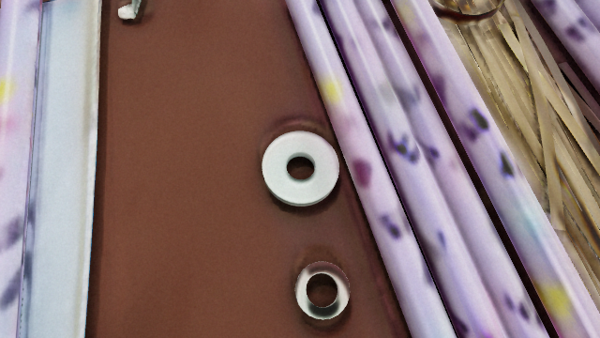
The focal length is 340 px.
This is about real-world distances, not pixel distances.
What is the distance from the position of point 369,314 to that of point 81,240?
0.228 meters

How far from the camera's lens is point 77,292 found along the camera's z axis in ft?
0.826

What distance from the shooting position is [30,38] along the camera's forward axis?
317 millimetres

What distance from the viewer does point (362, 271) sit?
10.74 inches

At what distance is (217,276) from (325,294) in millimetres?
85

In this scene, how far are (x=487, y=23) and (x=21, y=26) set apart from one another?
0.455 meters

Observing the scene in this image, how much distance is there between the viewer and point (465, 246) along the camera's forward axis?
0.265 metres

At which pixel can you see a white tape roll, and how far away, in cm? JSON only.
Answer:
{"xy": [321, 181], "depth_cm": 28.7}

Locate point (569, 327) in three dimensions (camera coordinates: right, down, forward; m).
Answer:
(0.185, 0.109, 0.237)

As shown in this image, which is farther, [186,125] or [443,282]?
[186,125]

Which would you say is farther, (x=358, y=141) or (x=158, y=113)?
(x=158, y=113)

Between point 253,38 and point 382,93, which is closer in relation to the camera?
point 382,93

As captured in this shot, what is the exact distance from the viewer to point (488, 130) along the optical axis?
11.00 inches

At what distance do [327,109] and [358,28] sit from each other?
0.086 meters

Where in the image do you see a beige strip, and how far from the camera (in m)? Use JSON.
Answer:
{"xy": [585, 108], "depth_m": 0.332}

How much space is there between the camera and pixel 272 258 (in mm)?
274

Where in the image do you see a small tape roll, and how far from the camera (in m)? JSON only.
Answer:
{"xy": [333, 310], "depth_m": 0.251}

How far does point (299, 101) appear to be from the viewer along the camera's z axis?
32.8 cm

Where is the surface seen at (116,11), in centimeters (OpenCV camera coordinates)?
(-19.2, -16.4, 36.0)

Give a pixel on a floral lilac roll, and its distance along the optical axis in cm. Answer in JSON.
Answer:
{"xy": [341, 103], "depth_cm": 29.8}

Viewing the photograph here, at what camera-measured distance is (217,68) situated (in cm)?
33.9
